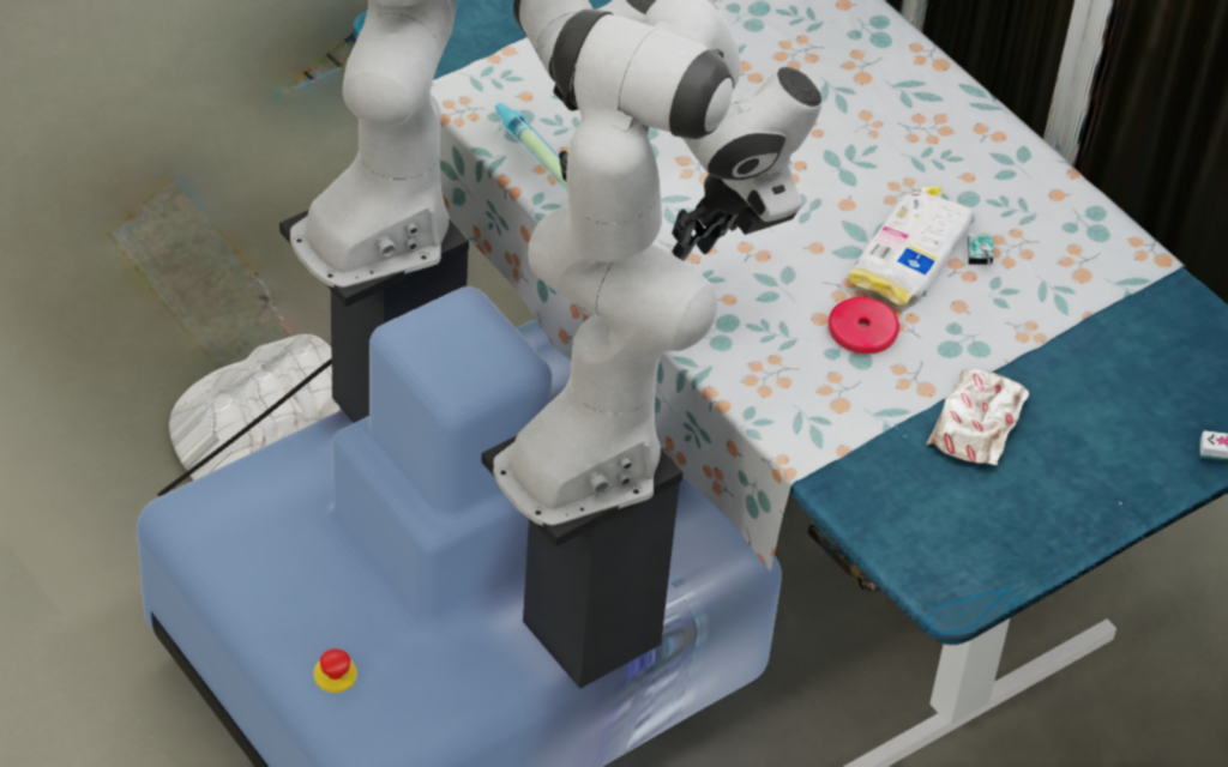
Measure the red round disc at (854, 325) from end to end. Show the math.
Physical span ≈ 9.9 cm
Opposite edges: (827, 325), (899, 325)
Span in the image = 899 - 827 = 72 px
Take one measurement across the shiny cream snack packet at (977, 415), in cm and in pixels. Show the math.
Physical span ≈ 9.4 cm
Opposite edges: (945, 401), (1010, 430)
Span in the image = sqrt((1010 - 945)^2 + (430 - 401)^2) = 71 px
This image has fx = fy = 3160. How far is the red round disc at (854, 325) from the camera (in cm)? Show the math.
Distance = focal length * physical span / span in the image = 3160 * 9.9 / 72 = 434.5 cm
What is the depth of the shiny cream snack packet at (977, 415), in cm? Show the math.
Distance = focal length * physical span / span in the image = 3160 * 9.4 / 71 = 418.4 cm
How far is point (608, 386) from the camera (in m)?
3.980
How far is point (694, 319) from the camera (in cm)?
384.1
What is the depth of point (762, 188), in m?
4.123
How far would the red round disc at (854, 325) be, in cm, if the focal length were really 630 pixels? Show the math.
Distance = focal length * physical span / span in the image = 630 * 9.9 / 72 = 86.6 cm
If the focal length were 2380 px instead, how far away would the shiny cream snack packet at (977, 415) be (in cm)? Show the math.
Distance = focal length * physical span / span in the image = 2380 * 9.4 / 71 = 315.1 cm
